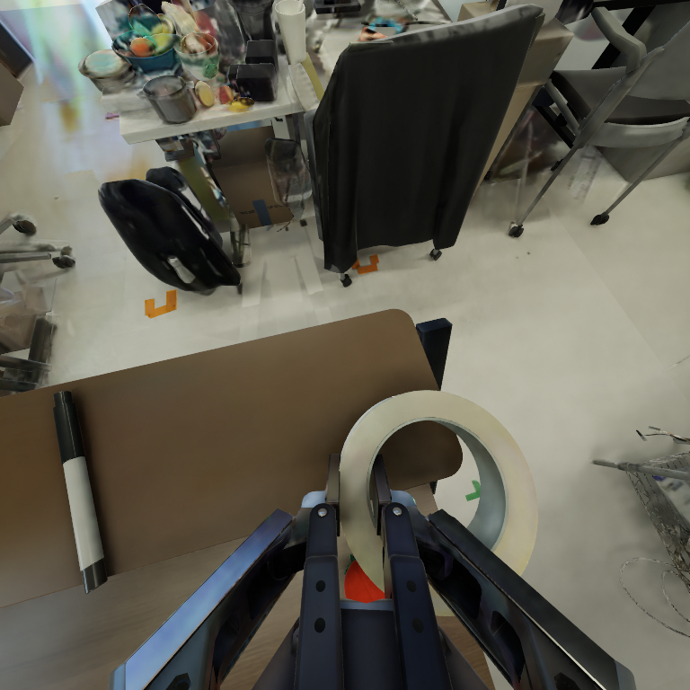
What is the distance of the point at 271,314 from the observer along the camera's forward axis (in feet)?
3.742

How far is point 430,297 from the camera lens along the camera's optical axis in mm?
1178

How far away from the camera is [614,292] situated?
119.8 centimetres

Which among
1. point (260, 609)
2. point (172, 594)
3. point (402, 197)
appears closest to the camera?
point (260, 609)

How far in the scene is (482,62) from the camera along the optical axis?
499 mm

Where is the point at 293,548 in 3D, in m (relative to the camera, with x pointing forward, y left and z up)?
(0.094, 0.021, -0.085)

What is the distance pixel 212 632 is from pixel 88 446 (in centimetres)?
19.9

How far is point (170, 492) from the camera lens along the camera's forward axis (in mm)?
169

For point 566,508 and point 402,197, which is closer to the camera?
point 402,197

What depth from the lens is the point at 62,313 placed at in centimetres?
113.2

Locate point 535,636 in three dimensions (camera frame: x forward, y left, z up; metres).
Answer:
(0.065, -0.054, -0.083)

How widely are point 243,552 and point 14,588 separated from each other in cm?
21.1

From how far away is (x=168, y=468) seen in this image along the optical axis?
174 mm

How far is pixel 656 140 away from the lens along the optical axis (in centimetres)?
93.7

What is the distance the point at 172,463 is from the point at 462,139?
0.926 metres

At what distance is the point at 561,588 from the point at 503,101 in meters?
1.558

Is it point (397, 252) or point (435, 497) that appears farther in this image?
point (397, 252)
